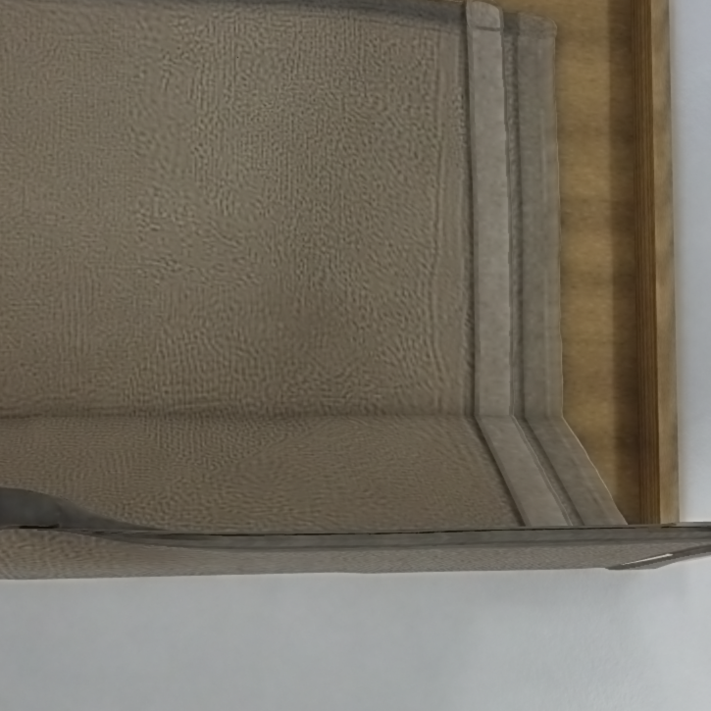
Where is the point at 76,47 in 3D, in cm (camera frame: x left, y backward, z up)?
(10.3, -37.2, 11.4)

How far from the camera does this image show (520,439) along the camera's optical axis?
1.216 feet

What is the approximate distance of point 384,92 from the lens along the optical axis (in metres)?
0.39

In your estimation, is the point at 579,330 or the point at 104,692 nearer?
the point at 104,692

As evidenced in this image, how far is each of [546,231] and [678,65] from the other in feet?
0.34

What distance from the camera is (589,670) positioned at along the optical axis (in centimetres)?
39.2

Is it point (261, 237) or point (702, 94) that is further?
point (702, 94)

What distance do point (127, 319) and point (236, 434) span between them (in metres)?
0.06

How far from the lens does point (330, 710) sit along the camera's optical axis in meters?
0.37

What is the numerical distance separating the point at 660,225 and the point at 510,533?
0.21m

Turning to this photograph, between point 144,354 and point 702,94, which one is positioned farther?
point 702,94

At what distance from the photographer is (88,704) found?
0.35 meters

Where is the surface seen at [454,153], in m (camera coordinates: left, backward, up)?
(-0.039, -0.396, 0.080)

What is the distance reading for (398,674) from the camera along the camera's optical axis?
1.235ft

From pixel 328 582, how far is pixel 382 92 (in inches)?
7.54

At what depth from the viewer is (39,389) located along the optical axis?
1.154ft

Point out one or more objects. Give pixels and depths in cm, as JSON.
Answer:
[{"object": "wooden tray wall", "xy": [656, 183], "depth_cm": 39.9}]

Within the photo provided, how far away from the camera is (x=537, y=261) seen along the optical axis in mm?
398
